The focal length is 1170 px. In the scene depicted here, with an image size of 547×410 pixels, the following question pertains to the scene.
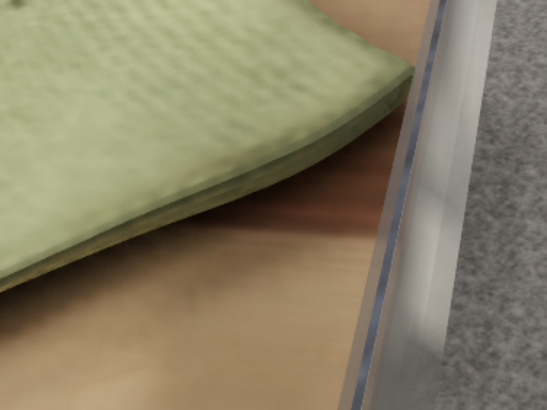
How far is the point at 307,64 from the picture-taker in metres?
0.137

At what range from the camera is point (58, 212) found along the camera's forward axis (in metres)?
0.123

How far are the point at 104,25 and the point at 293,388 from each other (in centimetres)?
5.8

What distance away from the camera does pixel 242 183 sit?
0.127 metres

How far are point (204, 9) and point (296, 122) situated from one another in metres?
0.027

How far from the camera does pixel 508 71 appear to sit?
1108 mm

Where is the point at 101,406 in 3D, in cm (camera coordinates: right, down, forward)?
(-1.7, 2.0, 11.5)

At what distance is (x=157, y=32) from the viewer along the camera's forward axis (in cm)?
14.5

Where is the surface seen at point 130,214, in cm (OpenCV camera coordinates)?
(-1.5, 0.1, 12.2)

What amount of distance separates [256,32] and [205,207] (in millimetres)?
26

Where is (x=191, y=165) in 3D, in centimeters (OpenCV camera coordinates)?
(-0.9, -0.4, 12.6)

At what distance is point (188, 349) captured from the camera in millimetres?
119

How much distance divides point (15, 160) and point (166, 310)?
0.080ft

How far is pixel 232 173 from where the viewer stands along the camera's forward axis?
12.5 cm

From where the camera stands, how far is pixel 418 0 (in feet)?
0.522

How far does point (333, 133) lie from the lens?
131 millimetres
